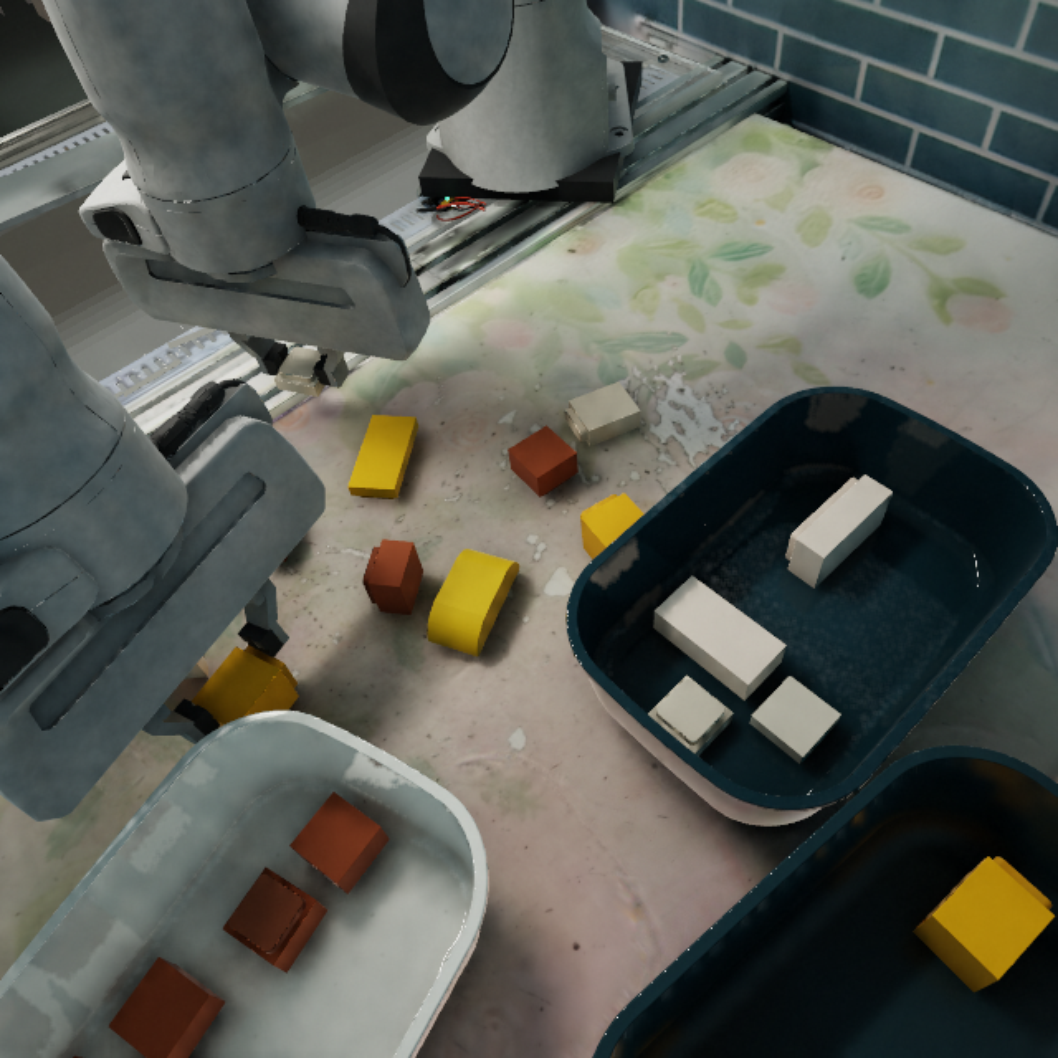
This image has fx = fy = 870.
open gripper how much for the reddish brown toy brick at (323, 842)?
1: 0.8 inches
2: 1.4 inches
Answer: 2: 1.4 inches
how wide would u say the long white toy brick at (744, 657) is
1: 1.4 inches
2: 0.8 inches
Answer: 1: 1.4 inches
Could you tell me how long the long white toy brick at (744, 657) is in the real world?
1: 2.6 inches
2: 4.0 inches
Answer: 1: 2.6 inches
What's the white toy brick at (604, 422)'s width?
1: 1.8 inches
2: 1.3 inches
Answer: 1: 1.8 inches
How long would a straight line from the yellow toy brick at (976, 919) to the reddish brown toy brick at (323, 842) be?
1: 3.6 inches
2: 11.4 inches
3: 2.0 inches
4: 6.4 inches
Answer: 2: 11.4 inches
how long the yellow toy brick at (976, 919) in real life
1: 2.0 inches
2: 3.3 inches
3: 0.8 inches
4: 1.2 inches
Answer: 1: 2.0 inches
